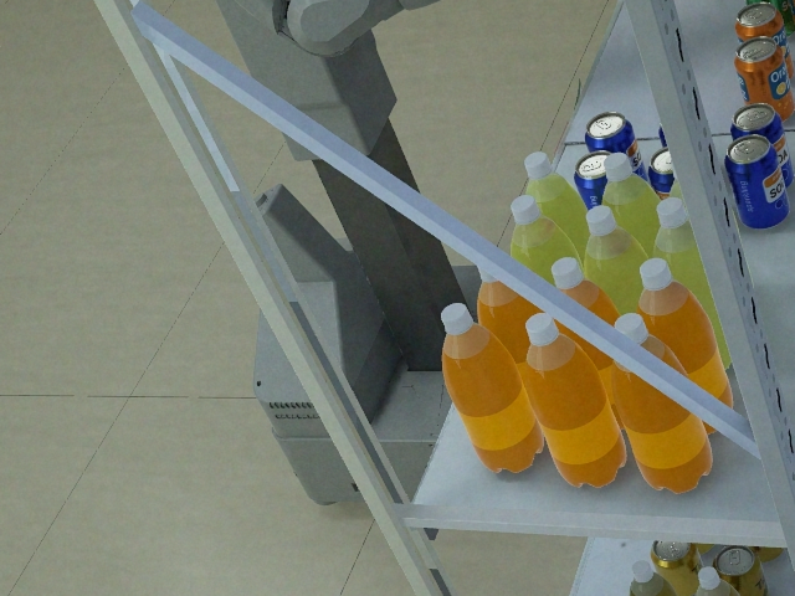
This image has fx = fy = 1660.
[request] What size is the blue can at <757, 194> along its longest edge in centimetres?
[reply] 12
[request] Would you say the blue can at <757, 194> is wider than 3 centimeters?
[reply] yes
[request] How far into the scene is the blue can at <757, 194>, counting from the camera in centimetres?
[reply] 209
